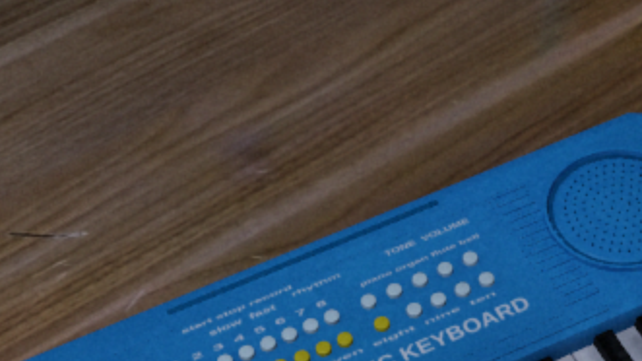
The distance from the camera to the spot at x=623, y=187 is 729 mm.
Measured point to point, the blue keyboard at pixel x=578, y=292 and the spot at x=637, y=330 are 29 mm apart.
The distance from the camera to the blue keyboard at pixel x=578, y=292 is 699 mm.
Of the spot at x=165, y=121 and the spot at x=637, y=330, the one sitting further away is the spot at x=165, y=121.
